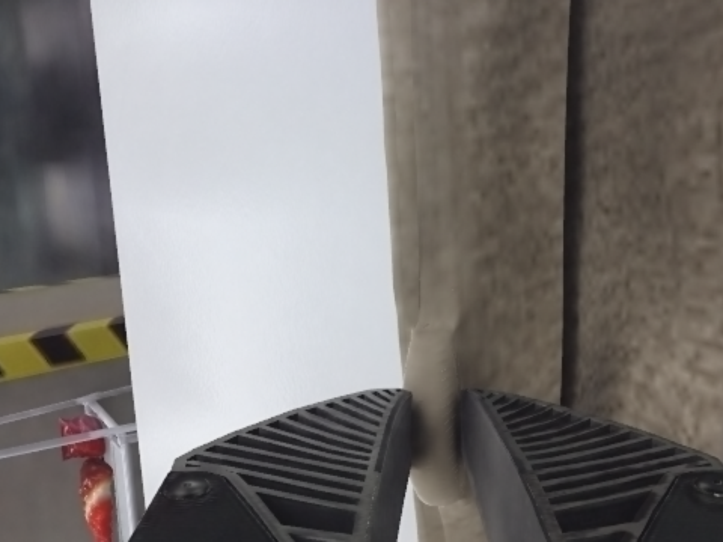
Q: Camera-to-rack at (x=125, y=508) range, in m?
A: about 1.798 m
Q: Estimate the camera's range to the snack bag at (x=97, y=499). (in m)
A: about 1.832 m
Q: The spot at (x=628, y=259) nearer to the lens than the spot at (x=207, y=182)? Yes or no?
A: yes
